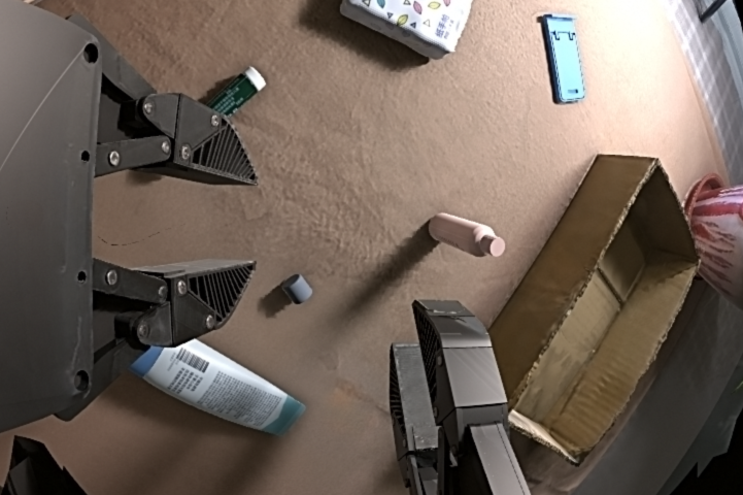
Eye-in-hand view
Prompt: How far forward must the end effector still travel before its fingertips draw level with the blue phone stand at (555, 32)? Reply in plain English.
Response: Approx. 14.3 cm.

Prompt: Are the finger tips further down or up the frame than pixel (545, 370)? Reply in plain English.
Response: The finger tips are further up in the frame.

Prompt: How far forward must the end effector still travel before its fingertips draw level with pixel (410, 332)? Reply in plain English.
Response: Approx. 13.3 cm.

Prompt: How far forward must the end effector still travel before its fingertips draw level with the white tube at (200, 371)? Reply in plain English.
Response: Approx. 3.4 cm.

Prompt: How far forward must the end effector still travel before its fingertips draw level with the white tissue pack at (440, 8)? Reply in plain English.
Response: Approx. 6.6 cm.

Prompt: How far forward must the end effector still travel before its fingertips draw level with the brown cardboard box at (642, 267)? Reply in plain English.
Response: Approx. 26.8 cm.

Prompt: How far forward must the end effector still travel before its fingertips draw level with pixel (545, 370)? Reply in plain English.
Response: Approx. 21.8 cm.

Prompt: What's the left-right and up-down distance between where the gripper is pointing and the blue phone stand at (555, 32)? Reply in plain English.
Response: 20.8 cm to the right and 17.0 cm up, then it's aligned.

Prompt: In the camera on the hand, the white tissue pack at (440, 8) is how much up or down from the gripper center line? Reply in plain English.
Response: Shift 14.4 cm up to line up.

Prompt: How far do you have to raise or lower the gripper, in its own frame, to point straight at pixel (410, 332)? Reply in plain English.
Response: The up/down offset of pixel (410, 332) from the tool axis, in gripper coordinates, is 8.5 cm down.

